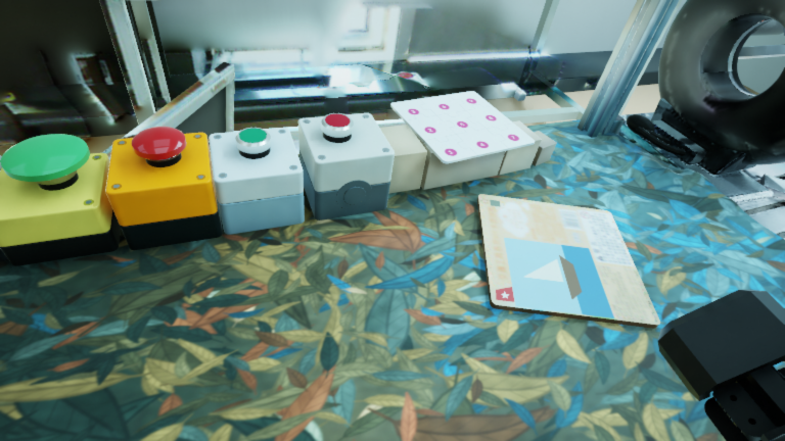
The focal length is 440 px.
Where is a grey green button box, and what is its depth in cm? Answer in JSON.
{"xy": [274, 179], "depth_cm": 37.0}
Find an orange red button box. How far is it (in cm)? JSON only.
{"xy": [164, 185], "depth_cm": 34.0}
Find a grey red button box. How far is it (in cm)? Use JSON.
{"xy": [356, 175], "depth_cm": 39.8}
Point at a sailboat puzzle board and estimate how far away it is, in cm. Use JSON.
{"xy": [585, 251], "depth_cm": 42.6}
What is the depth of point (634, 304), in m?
0.383
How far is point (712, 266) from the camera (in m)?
0.439
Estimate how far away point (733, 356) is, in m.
0.224
